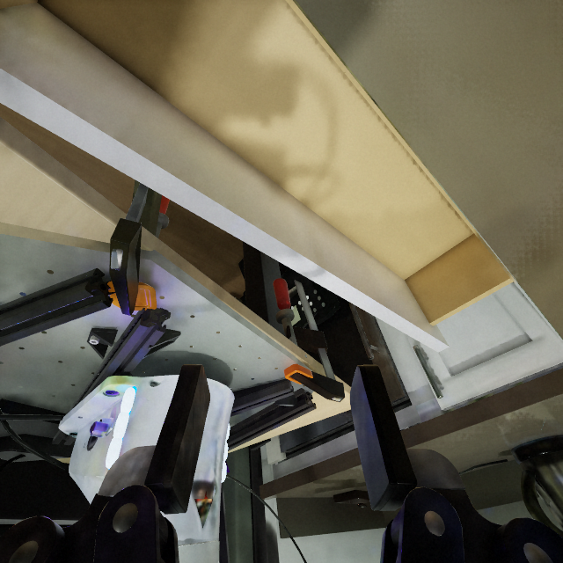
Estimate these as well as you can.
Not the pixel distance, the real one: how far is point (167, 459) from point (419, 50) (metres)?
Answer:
0.185 metres
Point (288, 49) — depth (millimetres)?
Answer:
263 millimetres
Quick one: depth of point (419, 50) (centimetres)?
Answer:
13.5 centimetres
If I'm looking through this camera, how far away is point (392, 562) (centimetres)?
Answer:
7.5 centimetres
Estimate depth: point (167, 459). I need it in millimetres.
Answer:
76 millimetres
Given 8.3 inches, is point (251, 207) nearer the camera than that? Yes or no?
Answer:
no
